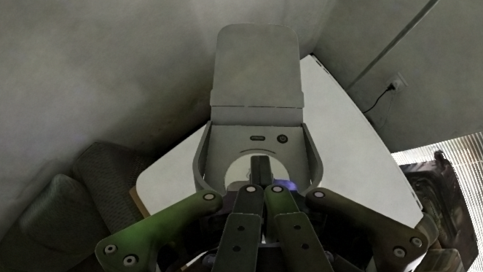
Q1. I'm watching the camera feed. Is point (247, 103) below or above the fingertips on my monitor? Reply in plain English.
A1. Point (247, 103) appears above the fingertips in the picture.

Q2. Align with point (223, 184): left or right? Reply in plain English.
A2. With respect to the fingers, point (223, 184) is located on the left.

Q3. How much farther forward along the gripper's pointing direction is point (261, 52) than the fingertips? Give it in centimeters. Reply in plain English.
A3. Depth-wise, along the approach, point (261, 52) lies in front of the fingers by 16.5 centimeters.

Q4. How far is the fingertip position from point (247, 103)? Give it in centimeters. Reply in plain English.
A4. The straight-line distance between the gripper tips and point (247, 103) is 13.0 centimeters.

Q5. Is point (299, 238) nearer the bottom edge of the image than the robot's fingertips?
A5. Yes.

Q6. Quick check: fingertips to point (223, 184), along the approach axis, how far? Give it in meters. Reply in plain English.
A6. In the pointing direction, the distance still to close between the jaws and point (223, 184) is 0.044 meters.

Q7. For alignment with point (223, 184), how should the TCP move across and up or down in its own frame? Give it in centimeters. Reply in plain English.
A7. The alignment correction needed for point (223, 184) in gripper coordinates is 3.1 centimeters left and 3.9 centimeters down.

